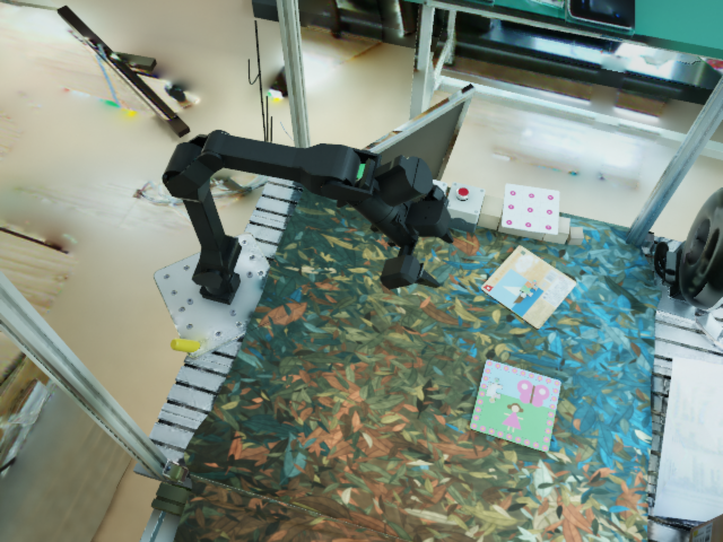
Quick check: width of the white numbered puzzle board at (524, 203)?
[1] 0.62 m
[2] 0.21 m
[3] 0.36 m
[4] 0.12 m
4
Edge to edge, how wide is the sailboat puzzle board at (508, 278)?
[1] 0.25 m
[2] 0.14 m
2
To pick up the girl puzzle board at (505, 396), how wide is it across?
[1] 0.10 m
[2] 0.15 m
2
